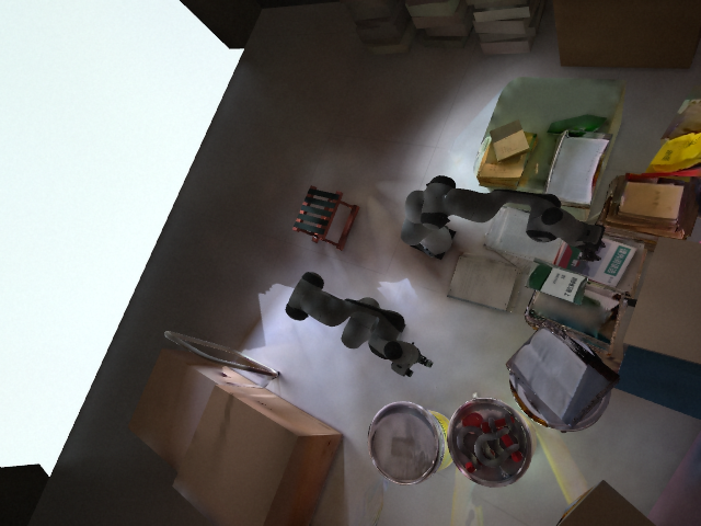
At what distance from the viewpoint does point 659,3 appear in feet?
5.690

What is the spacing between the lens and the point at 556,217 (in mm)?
1495

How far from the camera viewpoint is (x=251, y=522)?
1.927m

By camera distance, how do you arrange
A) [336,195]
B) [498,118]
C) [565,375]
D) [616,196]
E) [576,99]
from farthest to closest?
[336,195], [498,118], [576,99], [616,196], [565,375]

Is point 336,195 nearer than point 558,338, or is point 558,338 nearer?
point 558,338

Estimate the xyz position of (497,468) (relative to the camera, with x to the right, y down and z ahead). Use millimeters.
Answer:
(532, 742, 1566)

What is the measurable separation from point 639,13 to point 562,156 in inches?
27.44

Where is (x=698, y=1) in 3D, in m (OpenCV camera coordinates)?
(1.336, -1.003, 1.665)

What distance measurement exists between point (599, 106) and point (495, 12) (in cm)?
81.8

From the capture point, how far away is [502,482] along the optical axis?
153.3 cm

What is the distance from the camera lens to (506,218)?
7.166ft

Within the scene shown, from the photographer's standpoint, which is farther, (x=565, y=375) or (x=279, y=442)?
(x=279, y=442)

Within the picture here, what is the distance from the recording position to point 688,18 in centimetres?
174.4

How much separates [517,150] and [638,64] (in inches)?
33.27

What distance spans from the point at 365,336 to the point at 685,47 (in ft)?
6.191

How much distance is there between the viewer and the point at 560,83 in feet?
6.261

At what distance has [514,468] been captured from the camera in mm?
1541

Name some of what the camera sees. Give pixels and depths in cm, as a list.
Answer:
- cardboard box (254, 432): 205.1 cm
